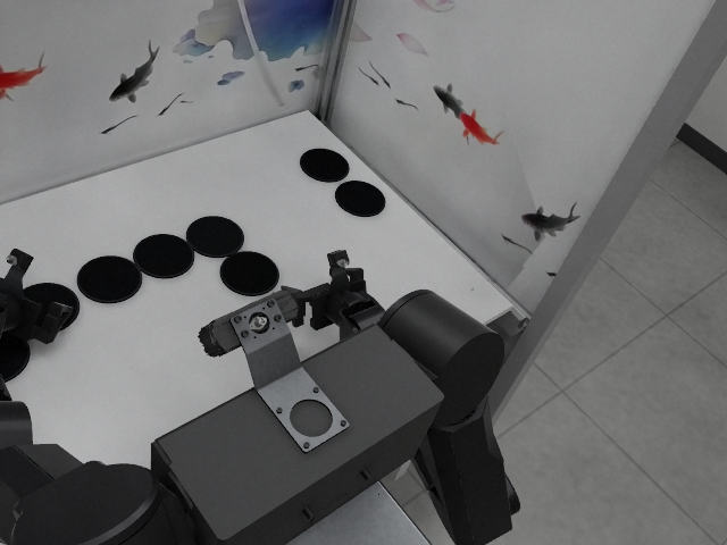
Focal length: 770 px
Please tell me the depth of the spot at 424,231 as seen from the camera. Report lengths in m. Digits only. 1.66
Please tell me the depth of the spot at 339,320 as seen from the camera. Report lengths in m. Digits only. 1.25
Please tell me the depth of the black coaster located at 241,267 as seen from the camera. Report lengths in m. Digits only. 1.48
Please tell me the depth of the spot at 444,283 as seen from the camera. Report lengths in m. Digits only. 1.57
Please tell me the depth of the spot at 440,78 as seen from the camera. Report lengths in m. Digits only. 1.58
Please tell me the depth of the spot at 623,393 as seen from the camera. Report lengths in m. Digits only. 2.45
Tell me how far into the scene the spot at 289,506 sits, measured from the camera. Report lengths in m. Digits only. 0.67
